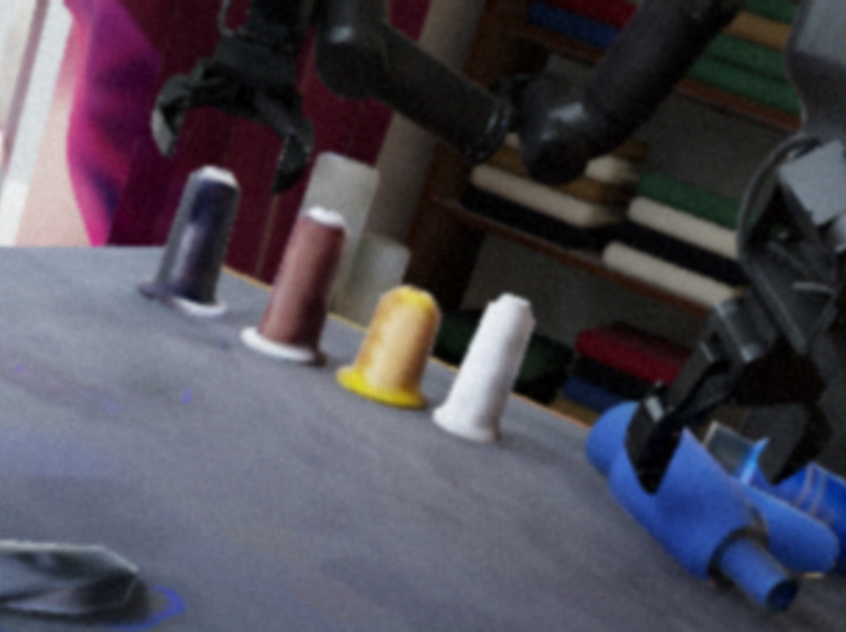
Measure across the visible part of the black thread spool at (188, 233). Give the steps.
Physical size ≈ 11.9 cm
Endpoints: (180, 310), (196, 172)
Size in the image = √((196 - 180)² + (310 - 172)²) = 139 px
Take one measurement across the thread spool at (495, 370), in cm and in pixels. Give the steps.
Physical size ≈ 11.9 cm
Endpoints: (463, 436), (529, 303)
Size in the image = √((529 - 463)² + (436 - 303)²) = 148 px
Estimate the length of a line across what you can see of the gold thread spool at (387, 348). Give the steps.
Physical size ≈ 9.5 cm
Endpoints: (380, 404), (395, 288)
Size in the image = √((395 - 380)² + (404 - 288)²) = 117 px
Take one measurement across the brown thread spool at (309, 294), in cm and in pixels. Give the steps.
Physical size ≈ 12.5 cm
Endpoints: (278, 360), (344, 224)
Size in the image = √((344 - 278)² + (360 - 224)²) = 151 px
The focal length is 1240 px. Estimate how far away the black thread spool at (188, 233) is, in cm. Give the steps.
Distance from the camera = focal length × physical size / size in the image = 1240 × 11.9 / 139 = 106.2 cm
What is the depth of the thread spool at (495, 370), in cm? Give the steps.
Distance from the camera = focal length × physical size / size in the image = 1240 × 11.9 / 148 = 99.7 cm
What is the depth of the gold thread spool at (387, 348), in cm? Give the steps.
Distance from the camera = focal length × physical size / size in the image = 1240 × 9.5 / 117 = 100.7 cm
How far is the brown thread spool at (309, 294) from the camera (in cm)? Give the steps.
Distance from the camera = focal length × physical size / size in the image = 1240 × 12.5 / 151 = 102.6 cm
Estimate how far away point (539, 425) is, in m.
1.121
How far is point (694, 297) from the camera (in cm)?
248.3
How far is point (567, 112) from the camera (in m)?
1.378
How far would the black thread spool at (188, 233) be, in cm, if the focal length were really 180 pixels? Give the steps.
Distance from the camera = focal length × physical size / size in the image = 180 × 11.9 / 139 = 15.4 cm
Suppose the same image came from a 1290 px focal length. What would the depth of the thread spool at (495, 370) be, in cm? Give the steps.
Distance from the camera = focal length × physical size / size in the image = 1290 × 11.9 / 148 = 103.7 cm
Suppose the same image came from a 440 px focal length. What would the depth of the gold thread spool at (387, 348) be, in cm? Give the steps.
Distance from the camera = focal length × physical size / size in the image = 440 × 9.5 / 117 = 35.7 cm
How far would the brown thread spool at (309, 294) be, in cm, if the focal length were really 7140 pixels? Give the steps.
Distance from the camera = focal length × physical size / size in the image = 7140 × 12.5 / 151 = 591.1 cm
